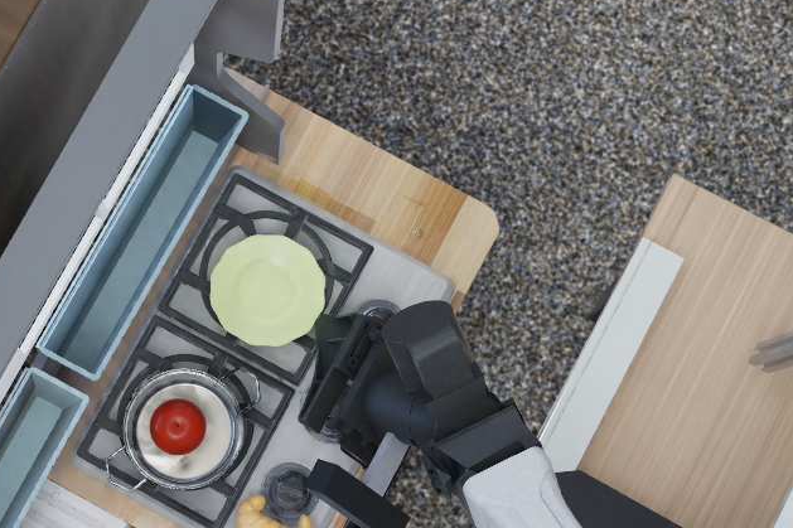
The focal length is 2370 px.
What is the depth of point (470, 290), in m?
2.575
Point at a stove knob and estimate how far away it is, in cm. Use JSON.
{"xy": [283, 493], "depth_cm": 197.2}
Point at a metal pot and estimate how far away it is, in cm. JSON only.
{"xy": [227, 429], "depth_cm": 197.6}
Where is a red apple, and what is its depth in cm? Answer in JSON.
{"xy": [175, 424], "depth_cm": 193.0}
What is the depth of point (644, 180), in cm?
260.6
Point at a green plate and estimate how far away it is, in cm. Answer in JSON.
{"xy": [251, 287], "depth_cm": 199.9}
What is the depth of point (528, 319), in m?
2.571
